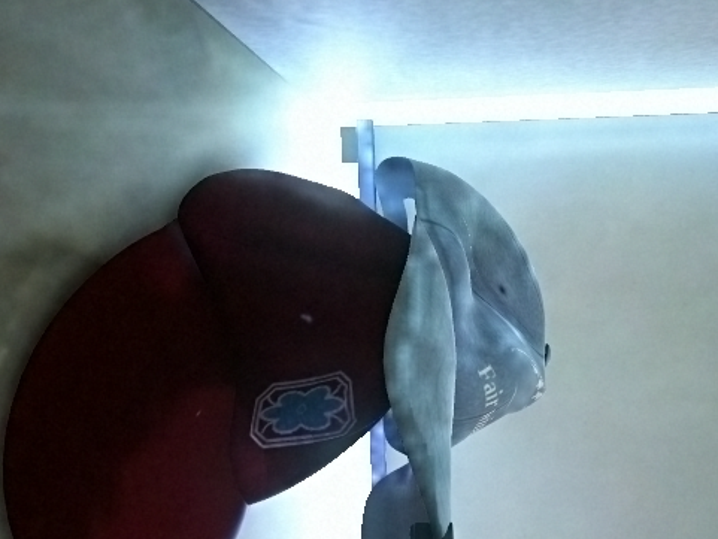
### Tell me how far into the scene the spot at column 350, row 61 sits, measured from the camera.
~365 mm.

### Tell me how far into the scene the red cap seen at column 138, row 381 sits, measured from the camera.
~206 mm.

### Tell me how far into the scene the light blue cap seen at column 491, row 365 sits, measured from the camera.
~212 mm.

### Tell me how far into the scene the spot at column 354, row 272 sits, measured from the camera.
~254 mm.

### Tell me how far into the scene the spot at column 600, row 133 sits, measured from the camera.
~449 mm.

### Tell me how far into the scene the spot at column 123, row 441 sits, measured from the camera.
~199 mm.

